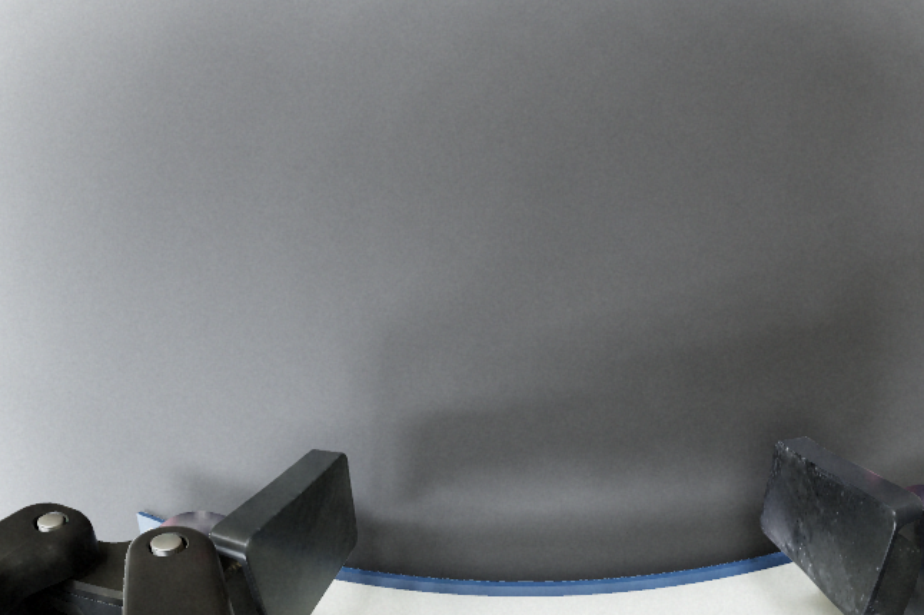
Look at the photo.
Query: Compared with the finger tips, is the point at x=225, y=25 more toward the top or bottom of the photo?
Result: top
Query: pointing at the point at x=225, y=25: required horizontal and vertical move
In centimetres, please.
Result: 9.9 cm to the left, 12.0 cm up
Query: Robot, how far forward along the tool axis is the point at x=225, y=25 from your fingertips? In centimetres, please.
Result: 1.1 cm
